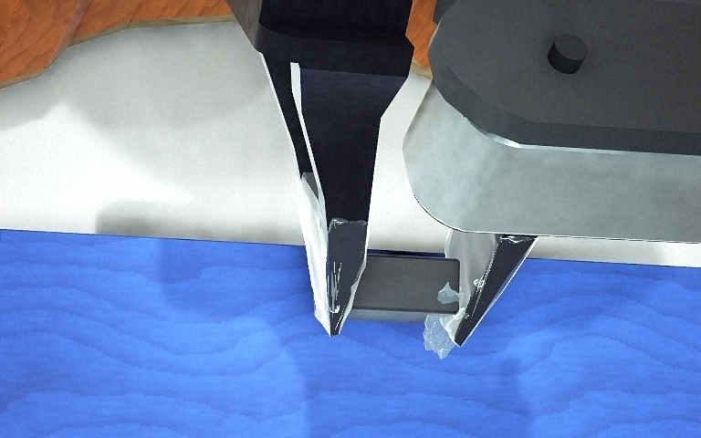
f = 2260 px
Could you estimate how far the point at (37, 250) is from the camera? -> 47.2 cm.
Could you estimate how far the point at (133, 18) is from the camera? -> 55.7 cm.
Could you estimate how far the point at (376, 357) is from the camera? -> 49.4 cm.
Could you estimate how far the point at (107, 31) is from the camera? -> 55.7 cm.
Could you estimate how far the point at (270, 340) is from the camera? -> 48.6 cm.
